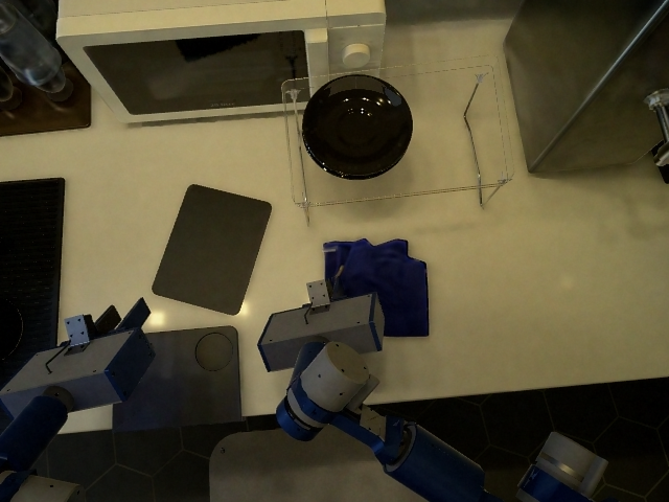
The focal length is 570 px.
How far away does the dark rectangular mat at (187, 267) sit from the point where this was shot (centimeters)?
About 92.5 centimetres
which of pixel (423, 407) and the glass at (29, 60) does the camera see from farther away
Pixel (423, 407)
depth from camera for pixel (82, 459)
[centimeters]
About 169.4 centimetres
